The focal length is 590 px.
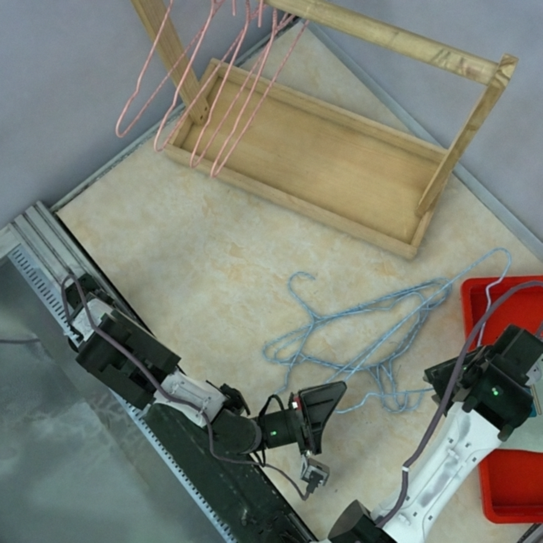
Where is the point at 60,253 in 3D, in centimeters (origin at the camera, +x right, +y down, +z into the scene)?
(-45.7, -3.9, 126.7)

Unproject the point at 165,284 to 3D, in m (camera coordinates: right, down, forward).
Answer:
(-0.225, 0.028, 1.237)

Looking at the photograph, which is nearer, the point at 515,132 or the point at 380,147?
the point at 515,132

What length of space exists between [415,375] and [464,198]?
39.0 centimetres

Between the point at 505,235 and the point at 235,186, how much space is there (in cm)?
58.1

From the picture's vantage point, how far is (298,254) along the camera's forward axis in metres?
1.235

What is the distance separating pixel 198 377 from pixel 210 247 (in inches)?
10.74

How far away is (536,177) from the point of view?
109.7 cm

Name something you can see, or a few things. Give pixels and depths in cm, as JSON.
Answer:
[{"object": "wooden hanger rack", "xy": [366, 157], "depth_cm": 127.0}, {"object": "pink hanger", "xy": [269, 48], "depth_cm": 82.0}]

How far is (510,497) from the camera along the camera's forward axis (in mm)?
1102

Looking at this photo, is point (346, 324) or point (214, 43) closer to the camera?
point (346, 324)

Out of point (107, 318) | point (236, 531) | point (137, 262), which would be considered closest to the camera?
point (107, 318)

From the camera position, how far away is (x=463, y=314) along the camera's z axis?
1116mm

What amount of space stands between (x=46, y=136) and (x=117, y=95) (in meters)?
0.168

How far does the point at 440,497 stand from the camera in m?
0.690

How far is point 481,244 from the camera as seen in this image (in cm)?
121.8

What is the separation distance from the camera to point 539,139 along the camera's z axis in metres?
1.011

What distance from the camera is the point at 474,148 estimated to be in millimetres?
1193
